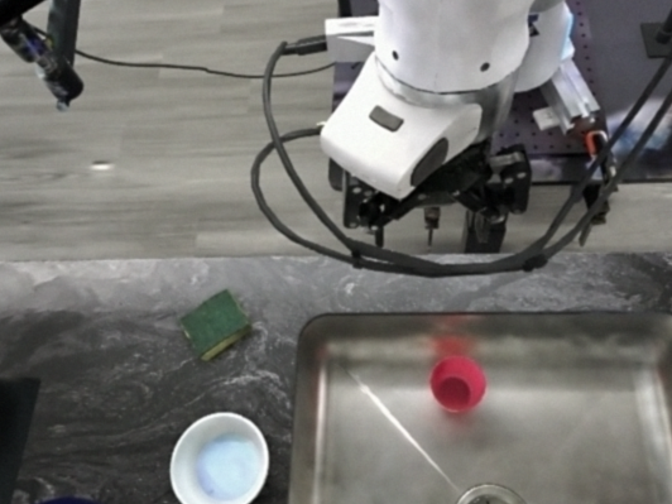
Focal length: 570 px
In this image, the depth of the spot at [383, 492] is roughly 82.3cm.
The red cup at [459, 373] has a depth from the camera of 86.6cm.
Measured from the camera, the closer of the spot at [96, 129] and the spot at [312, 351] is the spot at [312, 351].
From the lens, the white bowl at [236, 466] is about 71.2cm away.
